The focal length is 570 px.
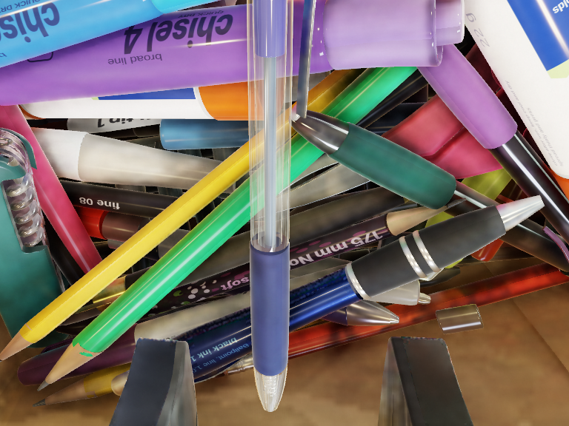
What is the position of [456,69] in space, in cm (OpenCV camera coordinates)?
(4.0, -3.4, 13.4)

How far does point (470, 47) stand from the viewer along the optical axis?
15.6cm

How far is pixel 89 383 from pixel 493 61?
0.509 ft

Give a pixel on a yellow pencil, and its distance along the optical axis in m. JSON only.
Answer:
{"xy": [81, 296], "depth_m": 0.165}

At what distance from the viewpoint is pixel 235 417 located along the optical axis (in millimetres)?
173

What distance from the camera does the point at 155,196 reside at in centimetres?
18.3

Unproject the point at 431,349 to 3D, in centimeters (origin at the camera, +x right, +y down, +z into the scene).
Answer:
(1.9, 1.8, 7.5)

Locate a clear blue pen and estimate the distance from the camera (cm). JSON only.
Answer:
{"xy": [269, 359], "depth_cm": 15.0}

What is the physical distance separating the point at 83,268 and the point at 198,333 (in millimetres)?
51

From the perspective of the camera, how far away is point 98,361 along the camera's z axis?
18.8 centimetres

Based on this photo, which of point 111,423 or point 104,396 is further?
point 104,396

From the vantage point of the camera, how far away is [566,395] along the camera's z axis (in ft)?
0.54

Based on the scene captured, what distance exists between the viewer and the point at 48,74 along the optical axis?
0.14 m

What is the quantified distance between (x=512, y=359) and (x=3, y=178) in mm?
160

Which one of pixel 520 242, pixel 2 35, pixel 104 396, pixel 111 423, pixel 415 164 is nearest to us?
pixel 111 423

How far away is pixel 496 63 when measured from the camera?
0.423 feet

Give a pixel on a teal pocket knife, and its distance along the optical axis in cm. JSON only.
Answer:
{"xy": [4, 209], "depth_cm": 15.7}

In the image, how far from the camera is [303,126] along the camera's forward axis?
5.22 inches

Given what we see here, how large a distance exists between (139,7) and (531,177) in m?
0.11

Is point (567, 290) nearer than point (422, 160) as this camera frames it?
No

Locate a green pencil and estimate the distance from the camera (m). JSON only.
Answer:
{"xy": [160, 275], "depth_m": 0.160}
